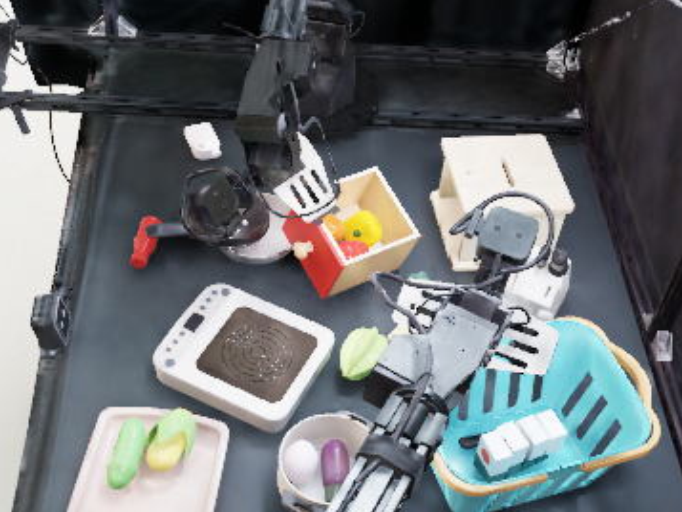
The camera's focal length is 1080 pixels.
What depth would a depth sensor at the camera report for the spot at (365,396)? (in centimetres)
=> about 81 cm
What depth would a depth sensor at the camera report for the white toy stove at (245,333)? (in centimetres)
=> about 130 cm
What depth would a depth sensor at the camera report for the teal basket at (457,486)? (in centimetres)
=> about 107 cm
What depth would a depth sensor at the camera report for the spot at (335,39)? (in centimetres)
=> about 155 cm
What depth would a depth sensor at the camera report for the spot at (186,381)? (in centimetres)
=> about 124 cm
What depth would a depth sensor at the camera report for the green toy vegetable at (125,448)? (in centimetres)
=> about 117 cm
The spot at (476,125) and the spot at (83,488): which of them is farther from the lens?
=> the spot at (476,125)
